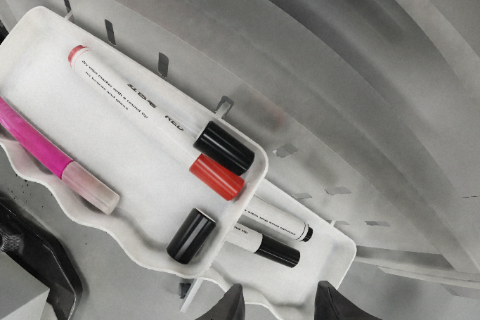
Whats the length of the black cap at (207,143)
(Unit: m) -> Somewhere around 0.032 m.
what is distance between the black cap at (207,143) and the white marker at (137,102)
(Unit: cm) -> Best guess: 4.9 cm.
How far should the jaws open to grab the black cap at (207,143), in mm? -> 16 mm
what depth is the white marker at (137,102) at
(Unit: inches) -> That's 4.8 in.
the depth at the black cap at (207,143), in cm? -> The camera is 12.4 cm from the black cap at (207,143).
